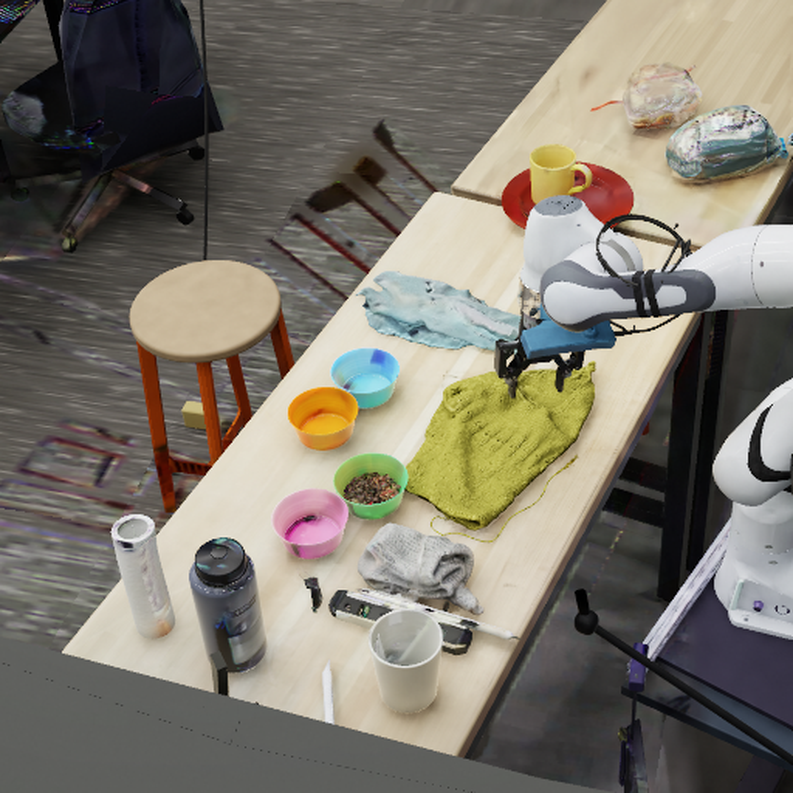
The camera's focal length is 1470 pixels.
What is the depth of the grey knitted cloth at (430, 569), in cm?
218.4
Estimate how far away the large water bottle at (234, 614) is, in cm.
204.4
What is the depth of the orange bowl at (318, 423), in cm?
250.1
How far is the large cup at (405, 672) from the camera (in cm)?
203.0
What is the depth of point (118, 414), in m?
3.963
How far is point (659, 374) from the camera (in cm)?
252.6
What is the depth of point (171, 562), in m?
2.266
